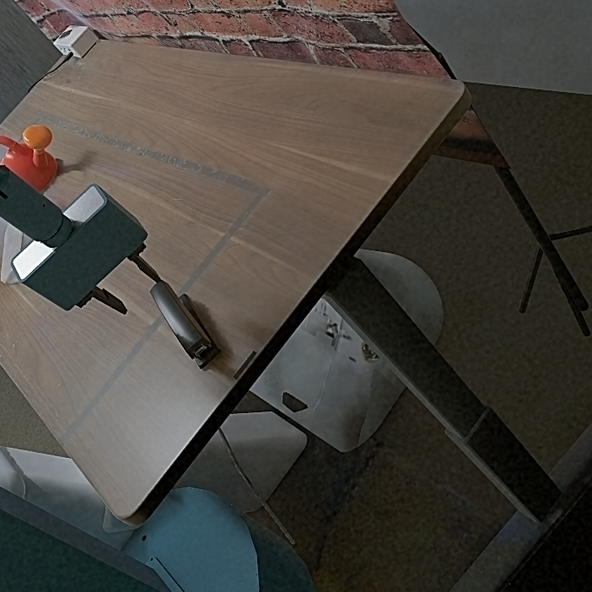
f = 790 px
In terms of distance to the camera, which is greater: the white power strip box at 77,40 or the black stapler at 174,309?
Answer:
the white power strip box
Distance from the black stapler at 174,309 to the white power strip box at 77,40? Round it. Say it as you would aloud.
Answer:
four feet
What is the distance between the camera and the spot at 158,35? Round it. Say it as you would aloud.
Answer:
six feet
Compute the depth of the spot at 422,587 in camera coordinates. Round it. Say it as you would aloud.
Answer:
five feet
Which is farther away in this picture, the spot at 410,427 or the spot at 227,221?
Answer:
the spot at 410,427
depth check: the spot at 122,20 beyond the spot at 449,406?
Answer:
yes
